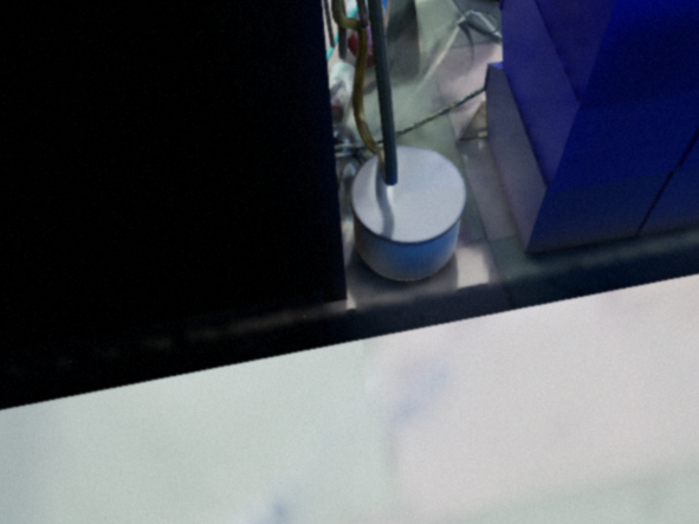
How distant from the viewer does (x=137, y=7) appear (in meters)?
0.461

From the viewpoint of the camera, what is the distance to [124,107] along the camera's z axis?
1.748 ft

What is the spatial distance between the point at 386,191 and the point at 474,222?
0.464 ft

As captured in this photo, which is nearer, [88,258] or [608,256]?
[88,258]

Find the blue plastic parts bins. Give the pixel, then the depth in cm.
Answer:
[678, 194], 81.7 cm

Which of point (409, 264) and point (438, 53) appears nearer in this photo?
point (409, 264)

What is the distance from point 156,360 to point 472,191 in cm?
40.7

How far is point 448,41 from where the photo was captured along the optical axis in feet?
3.398

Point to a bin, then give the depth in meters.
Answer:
[569, 148], 0.702 meters

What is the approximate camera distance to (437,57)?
102.4 cm

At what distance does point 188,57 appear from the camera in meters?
0.504

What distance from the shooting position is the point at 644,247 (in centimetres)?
88.0

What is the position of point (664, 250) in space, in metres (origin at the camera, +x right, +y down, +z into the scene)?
(0.355, -0.013, 0.877)

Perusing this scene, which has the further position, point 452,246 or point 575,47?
point 452,246

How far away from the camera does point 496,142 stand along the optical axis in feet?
3.003

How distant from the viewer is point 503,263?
87.7cm

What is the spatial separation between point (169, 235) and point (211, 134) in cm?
14.1

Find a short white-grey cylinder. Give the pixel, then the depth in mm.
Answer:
(400, 228), 793 mm

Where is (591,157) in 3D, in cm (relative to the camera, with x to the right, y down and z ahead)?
(22.6, -9.7, 72.3)

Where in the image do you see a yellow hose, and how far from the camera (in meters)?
(388, 155), 0.732 meters

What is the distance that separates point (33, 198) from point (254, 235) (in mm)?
192
